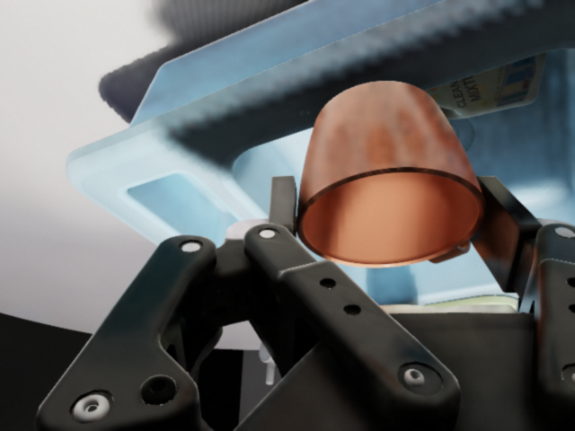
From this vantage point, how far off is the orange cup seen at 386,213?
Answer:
187 mm.
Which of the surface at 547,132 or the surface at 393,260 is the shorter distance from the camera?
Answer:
The surface at 393,260.
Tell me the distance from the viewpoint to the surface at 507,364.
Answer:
86 mm.
